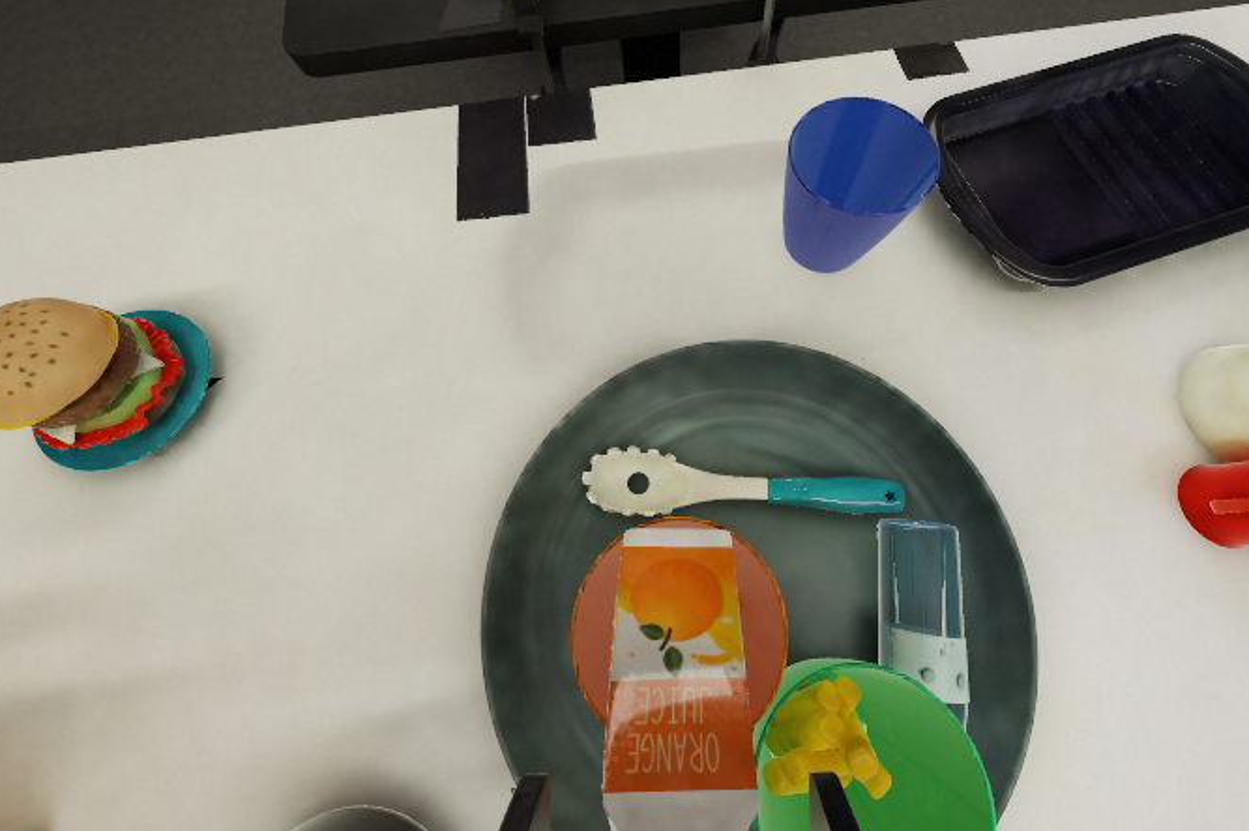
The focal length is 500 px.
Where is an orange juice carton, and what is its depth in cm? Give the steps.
Position in the image: (663, 691)
Edge pixels: (603, 757), (754, 757)
Span in the image = 754 − 603 = 151 px
Physical span ≈ 4.0 cm
Depth = focal length × physical span ÷ span in the image = 500 × 4.0 ÷ 151 = 13.2 cm
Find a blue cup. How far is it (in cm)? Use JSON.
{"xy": [854, 163], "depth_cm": 30.5}
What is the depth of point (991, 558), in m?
0.24
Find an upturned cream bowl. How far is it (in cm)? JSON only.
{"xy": [1236, 384], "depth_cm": 27.1}
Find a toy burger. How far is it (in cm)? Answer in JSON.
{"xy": [6, 373], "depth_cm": 23.3}
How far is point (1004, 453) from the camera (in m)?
0.28
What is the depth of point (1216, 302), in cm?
31.5
